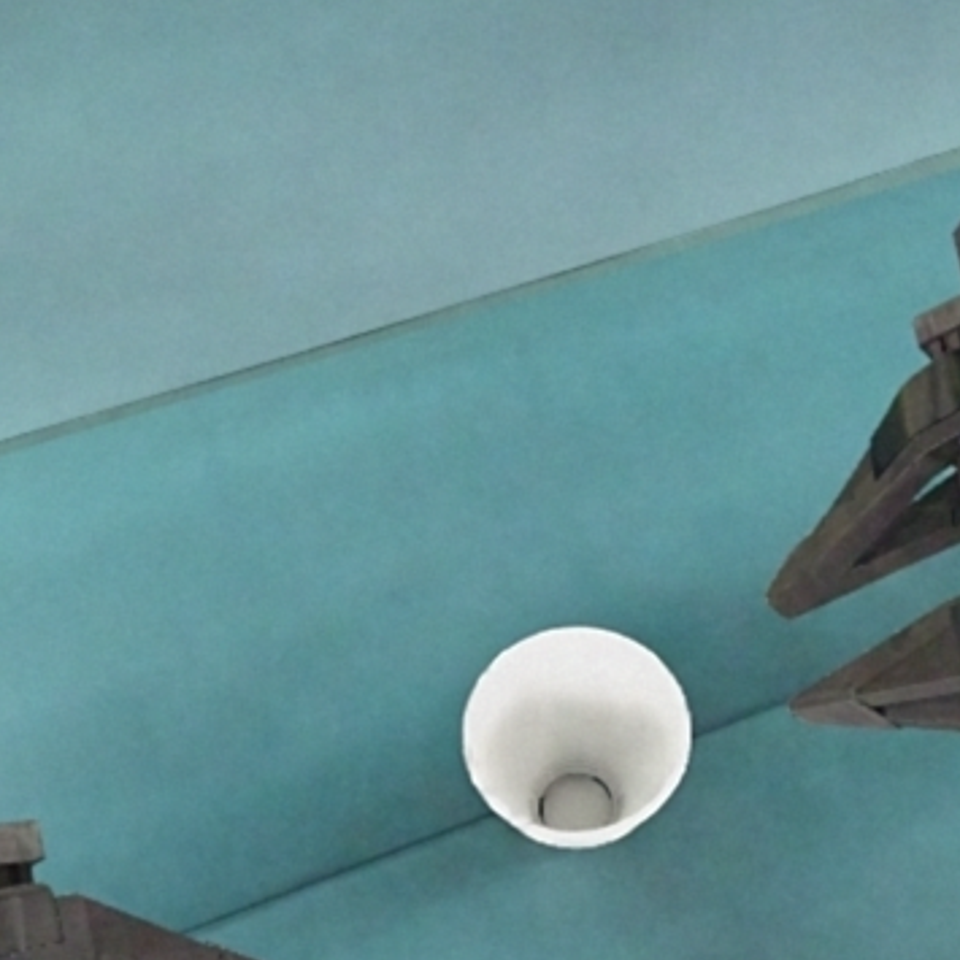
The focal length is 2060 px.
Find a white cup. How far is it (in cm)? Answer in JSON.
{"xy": [542, 723], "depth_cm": 78.7}
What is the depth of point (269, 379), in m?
0.898
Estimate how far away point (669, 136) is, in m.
0.904
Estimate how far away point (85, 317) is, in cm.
84.2
